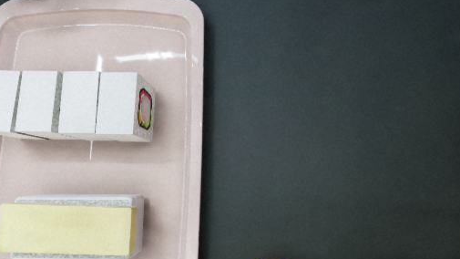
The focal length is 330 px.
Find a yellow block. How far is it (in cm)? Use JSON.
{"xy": [77, 220], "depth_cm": 18.2}
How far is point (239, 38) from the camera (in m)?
0.233
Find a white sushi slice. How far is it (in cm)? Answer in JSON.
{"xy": [73, 84], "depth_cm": 19.1}
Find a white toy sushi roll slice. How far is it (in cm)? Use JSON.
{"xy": [124, 91], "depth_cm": 18.9}
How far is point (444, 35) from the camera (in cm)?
22.8
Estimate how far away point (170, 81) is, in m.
0.228
